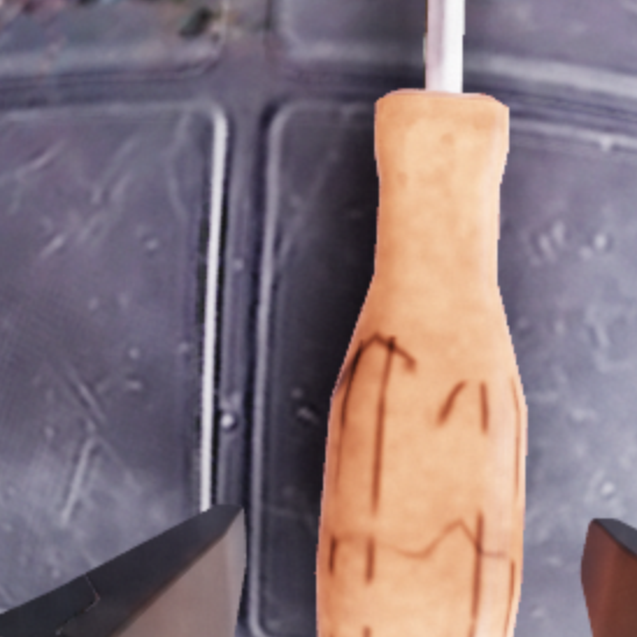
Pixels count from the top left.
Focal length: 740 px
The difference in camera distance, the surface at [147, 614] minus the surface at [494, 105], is -2.9 cm.
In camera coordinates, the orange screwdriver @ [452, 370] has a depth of 9.5 cm.
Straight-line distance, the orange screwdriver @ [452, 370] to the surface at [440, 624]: 3.5 cm.
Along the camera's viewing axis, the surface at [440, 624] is 9.3 cm out.
